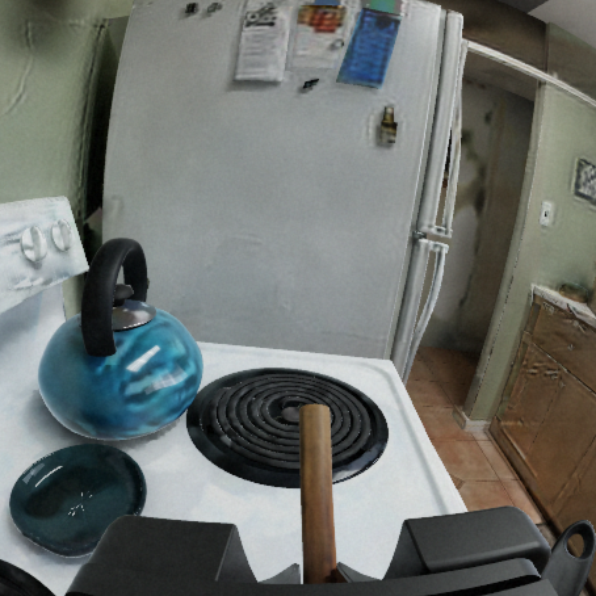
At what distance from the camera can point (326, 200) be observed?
747mm

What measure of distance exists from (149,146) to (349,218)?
45.7 cm

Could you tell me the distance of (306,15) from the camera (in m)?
0.629

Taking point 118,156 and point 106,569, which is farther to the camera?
point 118,156

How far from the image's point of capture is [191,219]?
0.757 meters

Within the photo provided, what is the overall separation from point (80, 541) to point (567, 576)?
0.347 m

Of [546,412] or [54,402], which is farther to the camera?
[546,412]

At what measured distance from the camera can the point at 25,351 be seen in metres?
0.466

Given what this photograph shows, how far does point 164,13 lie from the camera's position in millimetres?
624

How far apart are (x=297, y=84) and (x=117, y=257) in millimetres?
559

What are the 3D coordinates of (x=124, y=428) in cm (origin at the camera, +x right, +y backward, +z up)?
(-17.2, -31.8, -12.1)

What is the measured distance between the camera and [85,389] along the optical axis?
30.3cm

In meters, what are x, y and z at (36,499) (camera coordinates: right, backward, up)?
(-0.242, -0.239, -0.166)

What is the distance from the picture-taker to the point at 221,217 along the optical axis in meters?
0.756

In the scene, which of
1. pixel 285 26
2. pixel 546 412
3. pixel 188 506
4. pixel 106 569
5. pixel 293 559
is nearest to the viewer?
pixel 106 569

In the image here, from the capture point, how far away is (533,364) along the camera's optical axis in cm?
158.8

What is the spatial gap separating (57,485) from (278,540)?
21.5 cm
